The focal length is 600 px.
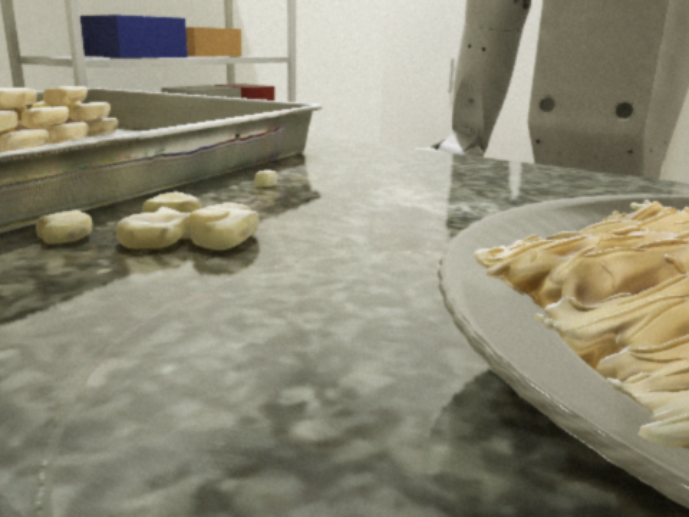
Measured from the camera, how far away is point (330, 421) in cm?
15.1

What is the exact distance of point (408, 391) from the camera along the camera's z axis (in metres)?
0.17

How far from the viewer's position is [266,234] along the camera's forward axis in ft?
0.97

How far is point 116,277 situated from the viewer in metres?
0.24

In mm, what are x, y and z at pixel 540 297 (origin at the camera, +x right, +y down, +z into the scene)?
(51, 10, 160)

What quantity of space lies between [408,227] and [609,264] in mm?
163

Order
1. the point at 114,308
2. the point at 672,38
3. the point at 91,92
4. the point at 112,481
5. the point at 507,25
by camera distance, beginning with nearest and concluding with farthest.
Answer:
the point at 112,481, the point at 114,308, the point at 91,92, the point at 672,38, the point at 507,25

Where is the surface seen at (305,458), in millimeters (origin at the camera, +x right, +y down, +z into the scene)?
(-9, 46, 138)

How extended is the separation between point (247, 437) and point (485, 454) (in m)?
0.06

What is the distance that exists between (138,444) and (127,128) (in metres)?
0.53

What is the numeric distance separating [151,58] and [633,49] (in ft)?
5.86

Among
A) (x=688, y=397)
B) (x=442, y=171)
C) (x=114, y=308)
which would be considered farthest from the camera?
(x=442, y=171)

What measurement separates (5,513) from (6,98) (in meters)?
0.46

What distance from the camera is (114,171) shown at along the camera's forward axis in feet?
1.09

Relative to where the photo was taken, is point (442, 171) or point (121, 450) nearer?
point (121, 450)

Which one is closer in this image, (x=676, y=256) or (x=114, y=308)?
(x=676, y=256)

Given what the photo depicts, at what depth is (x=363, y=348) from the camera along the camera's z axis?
0.618 ft

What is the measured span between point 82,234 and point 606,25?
905 mm

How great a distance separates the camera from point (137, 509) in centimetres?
12.1

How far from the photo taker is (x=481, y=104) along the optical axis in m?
1.22

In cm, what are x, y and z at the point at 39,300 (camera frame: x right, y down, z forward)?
(-11.0, 1.5, 21.4)

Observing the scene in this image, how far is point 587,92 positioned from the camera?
97.3 cm

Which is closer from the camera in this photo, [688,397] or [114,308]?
[688,397]
